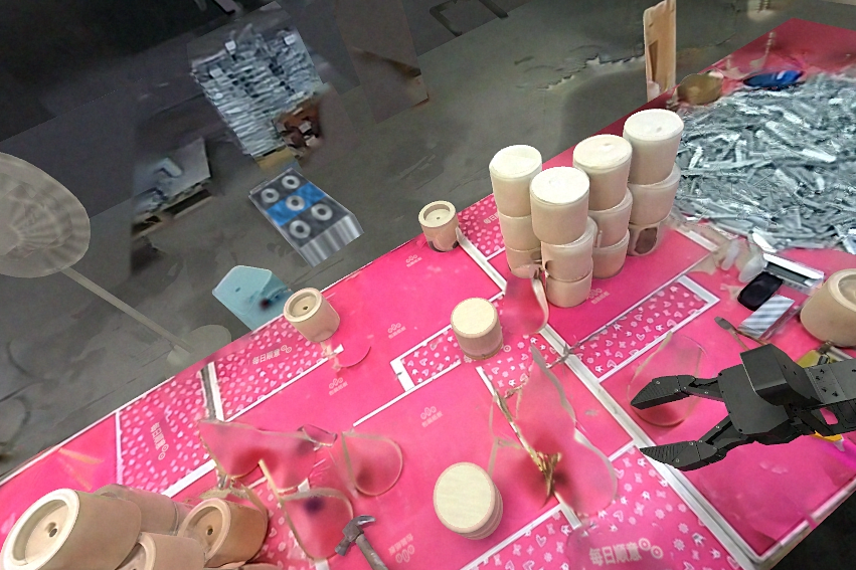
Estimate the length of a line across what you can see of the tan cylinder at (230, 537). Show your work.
True size: about 17.5 cm
Edge pixels: (181, 524), (260, 545)
Size in the image = sqrt((260 - 181)^2 + (545 - 524)^2) = 82 px
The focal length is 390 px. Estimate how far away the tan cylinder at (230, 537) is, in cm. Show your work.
Depth = focal length * true size / size in the image = 390 * 17.5 / 82 = 83.2 cm
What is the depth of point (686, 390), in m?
0.52
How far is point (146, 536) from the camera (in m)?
0.71
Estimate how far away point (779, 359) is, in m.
0.36
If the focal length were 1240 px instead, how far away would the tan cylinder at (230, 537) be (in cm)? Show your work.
Depth = focal length * true size / size in the image = 1240 * 17.5 / 82 = 264.6 cm
